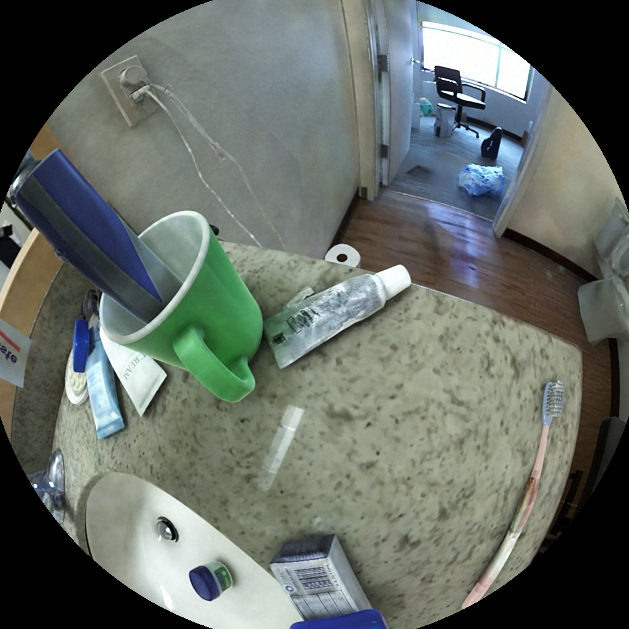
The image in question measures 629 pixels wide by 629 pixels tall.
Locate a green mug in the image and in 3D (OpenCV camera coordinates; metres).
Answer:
(187, 327), at (-0.051, 0.005, 0.082)

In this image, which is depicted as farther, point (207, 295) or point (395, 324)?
point (395, 324)

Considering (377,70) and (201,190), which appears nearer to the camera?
(201,190)

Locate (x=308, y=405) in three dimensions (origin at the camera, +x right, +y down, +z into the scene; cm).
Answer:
(-0.4, 5.6, 13.2)

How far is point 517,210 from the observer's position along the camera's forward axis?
920 millimetres

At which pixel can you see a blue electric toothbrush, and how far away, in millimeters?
[123,263], 62 millimeters

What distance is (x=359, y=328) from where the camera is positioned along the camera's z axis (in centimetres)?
14.8

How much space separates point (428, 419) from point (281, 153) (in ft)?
2.24

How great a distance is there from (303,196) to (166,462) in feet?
2.67

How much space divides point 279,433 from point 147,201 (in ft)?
1.23

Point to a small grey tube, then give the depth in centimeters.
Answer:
(316, 324), 14.1 centimeters

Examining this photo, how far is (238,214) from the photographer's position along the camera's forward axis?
0.48m

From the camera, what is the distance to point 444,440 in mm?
108

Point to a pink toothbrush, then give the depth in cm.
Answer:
(553, 398), 8.7 cm

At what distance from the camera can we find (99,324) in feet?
0.52

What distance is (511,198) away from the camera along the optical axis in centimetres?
89.0

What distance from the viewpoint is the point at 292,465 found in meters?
0.12

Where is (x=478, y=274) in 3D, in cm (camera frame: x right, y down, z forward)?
(94.7, -22.8, 106.2)

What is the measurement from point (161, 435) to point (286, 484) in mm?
105

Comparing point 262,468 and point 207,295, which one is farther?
point 262,468

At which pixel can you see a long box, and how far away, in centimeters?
(327, 570), 6.2 centimeters

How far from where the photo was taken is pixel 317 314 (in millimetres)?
141
